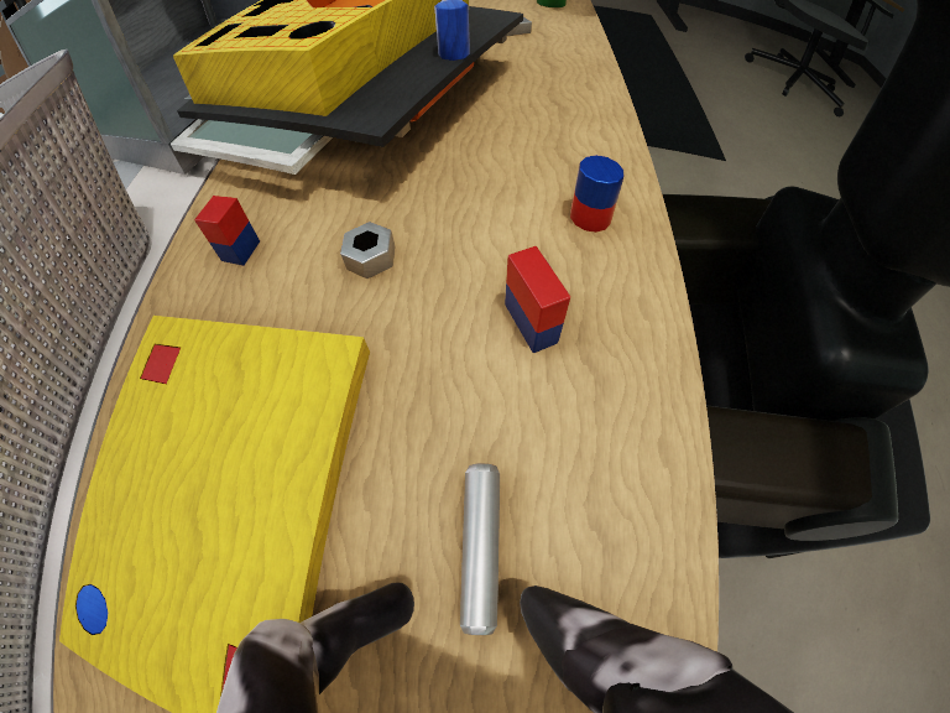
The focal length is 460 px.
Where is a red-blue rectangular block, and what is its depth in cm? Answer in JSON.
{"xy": [527, 293], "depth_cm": 15.6}
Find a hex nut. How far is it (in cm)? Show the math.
Pixel: (377, 248)
Endpoints: (343, 261), (393, 238)
Span in pixels = √((393 − 343)² + (261 − 238)²) = 55 px
Real span ≈ 2.4 cm
Distance from the camera = focal length × real span / span in pixels = 460 × 2.4 / 55 = 20.1 cm
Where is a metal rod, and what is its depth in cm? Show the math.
Pixel: (485, 498)
Endpoints: (462, 548), (498, 549)
Span in pixels = √((498 − 462)² + (549 − 548)²) = 36 px
Real span ≈ 1.1 cm
Distance from the camera = focal length × real span / span in pixels = 460 × 1.1 / 36 = 14.1 cm
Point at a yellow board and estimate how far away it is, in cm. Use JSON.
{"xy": [193, 475], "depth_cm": 14.2}
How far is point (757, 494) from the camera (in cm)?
32.3
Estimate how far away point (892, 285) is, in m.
0.267
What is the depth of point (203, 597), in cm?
12.2
